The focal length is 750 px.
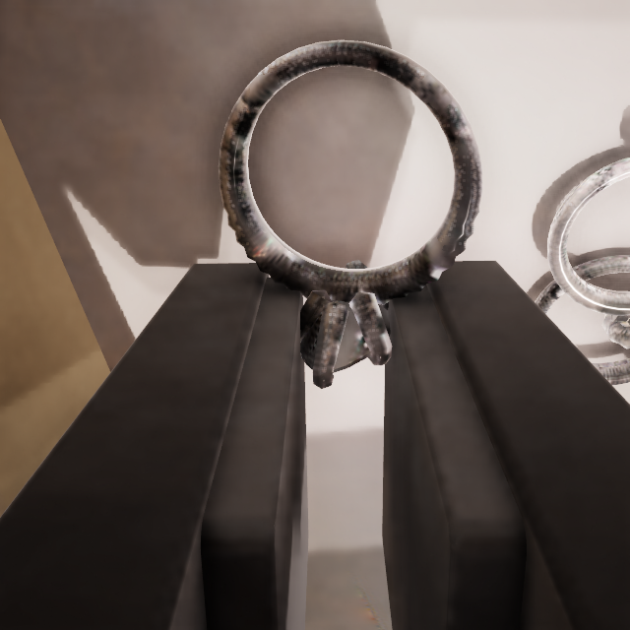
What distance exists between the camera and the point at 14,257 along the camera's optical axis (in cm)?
6.2

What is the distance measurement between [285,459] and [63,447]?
0.43 inches

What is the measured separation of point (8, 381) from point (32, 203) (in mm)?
17

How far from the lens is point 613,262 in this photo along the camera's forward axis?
0.273 ft

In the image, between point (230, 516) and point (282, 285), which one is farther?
point (282, 285)

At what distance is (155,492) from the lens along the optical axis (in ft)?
0.10

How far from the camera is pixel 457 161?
5.1 centimetres

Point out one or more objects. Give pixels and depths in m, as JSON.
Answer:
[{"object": "silver ring", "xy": [343, 310], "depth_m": 0.056}]

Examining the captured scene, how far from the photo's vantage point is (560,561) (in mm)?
27

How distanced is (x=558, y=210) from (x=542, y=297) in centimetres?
1.3

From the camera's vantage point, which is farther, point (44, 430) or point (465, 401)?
point (44, 430)

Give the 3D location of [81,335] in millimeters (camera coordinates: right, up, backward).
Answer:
(-22, -2, -70)

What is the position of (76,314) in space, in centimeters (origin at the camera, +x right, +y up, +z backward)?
(-2.2, 0.0, -7.0)

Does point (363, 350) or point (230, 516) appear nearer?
point (230, 516)

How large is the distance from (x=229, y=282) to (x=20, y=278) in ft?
0.06

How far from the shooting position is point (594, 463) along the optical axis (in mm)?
33

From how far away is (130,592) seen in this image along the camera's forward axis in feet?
0.08

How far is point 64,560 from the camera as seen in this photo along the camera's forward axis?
2.7 cm
